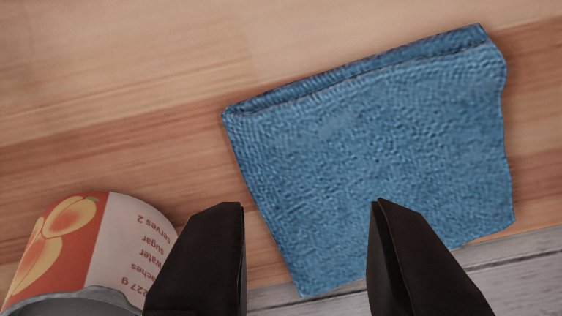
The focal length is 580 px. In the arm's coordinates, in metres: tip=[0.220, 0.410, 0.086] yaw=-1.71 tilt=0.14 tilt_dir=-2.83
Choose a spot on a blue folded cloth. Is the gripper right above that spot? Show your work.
Blue folded cloth: pixel (288, 145)
Going straight down, the gripper lands at: (282, 59)
Offset right in the image ≈ 0.001 m
Offset up in the image ≈ -0.031 m
Image right, in the arm's axes = (cos(yaw), sin(yaw)) = (cos(-1.71), sin(-1.71)) = (-0.139, -0.990)
Image up, in the arm's axes = (-sin(yaw), cos(yaw)) = (0.990, -0.139)
Move = offset right × image right + offset up × image up = 0.001 × (-0.139, -0.990) + (-0.031) × (0.990, -0.139) = (-0.031, 0.003) m
Goal = tip + move = (0.220, 0.410) + (-0.031, 0.003) = (0.189, 0.413) m
Length of the move = √((-0.031)² + 0.003²) = 0.031 m
Lined up (within 0.02 m)? 0.031 ≥ 0.02, so no
